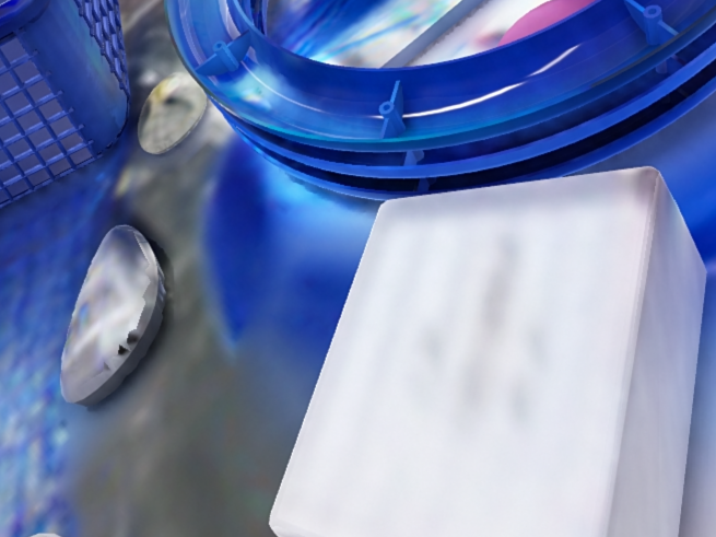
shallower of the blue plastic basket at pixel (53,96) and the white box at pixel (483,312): the white box
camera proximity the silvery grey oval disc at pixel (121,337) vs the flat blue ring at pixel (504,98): the flat blue ring
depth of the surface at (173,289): 41 centimeters
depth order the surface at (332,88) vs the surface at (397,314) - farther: the surface at (332,88)
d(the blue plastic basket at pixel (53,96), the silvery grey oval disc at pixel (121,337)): 13 centimeters
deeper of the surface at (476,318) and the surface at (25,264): the surface at (25,264)
